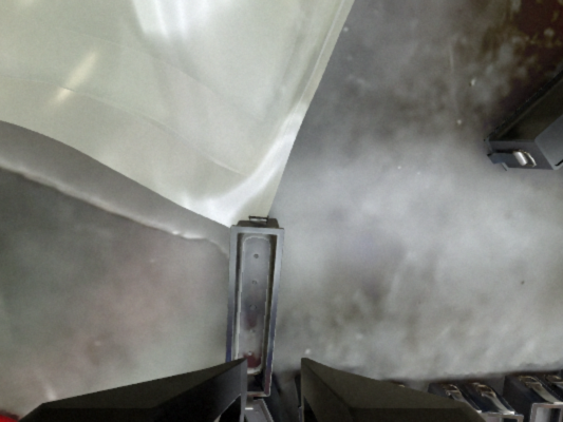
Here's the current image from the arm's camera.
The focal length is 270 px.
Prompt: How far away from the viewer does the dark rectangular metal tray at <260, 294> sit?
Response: 18.5cm.

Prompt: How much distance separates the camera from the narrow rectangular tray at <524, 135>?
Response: 16.3cm.

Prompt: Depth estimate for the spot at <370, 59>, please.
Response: 17.2cm.

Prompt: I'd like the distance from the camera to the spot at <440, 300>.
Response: 22.4cm.

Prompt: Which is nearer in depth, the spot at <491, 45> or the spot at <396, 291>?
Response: The spot at <491, 45>.

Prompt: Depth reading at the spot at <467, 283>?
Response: 22.0cm.

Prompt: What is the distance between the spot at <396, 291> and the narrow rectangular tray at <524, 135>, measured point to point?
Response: 14.0cm.

